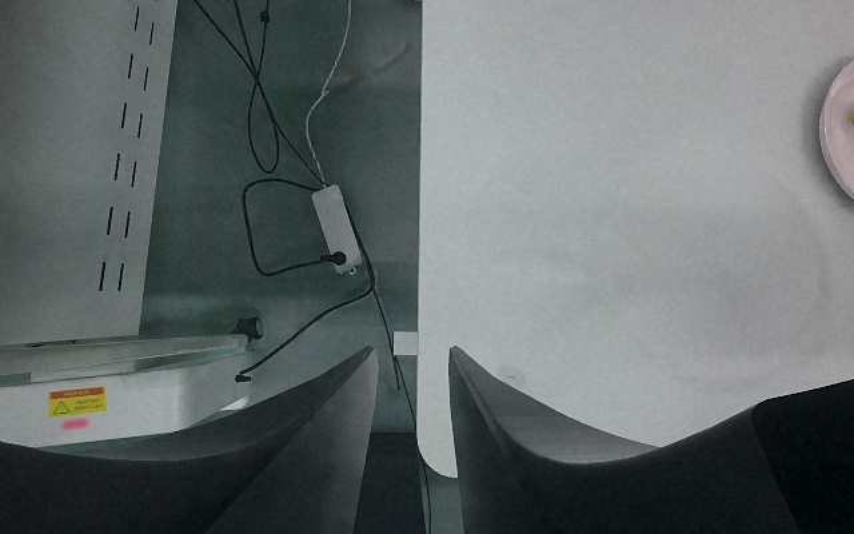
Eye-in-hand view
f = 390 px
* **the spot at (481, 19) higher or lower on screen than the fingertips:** higher
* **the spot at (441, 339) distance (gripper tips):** 23 cm
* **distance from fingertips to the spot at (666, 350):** 32 cm
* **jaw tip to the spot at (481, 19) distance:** 38 cm
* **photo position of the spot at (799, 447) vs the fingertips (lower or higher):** lower
